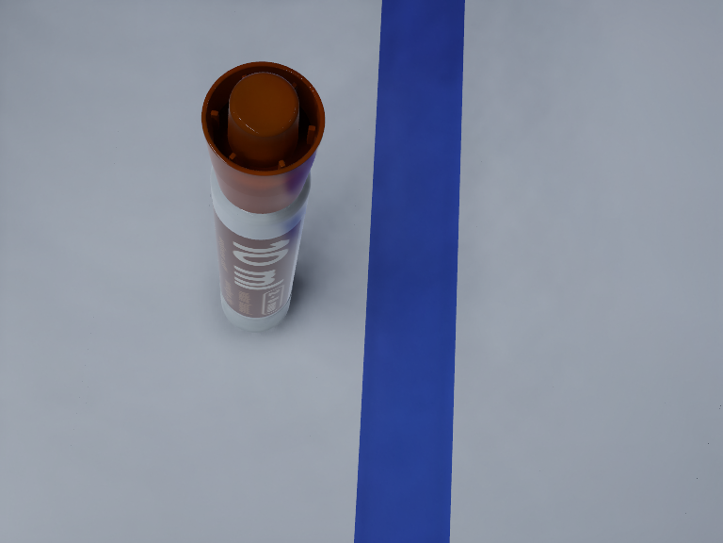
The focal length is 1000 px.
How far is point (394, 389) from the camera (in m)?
0.255
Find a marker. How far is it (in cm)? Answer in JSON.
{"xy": [255, 296], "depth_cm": 21.8}
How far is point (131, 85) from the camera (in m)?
0.269
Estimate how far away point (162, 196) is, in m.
0.262
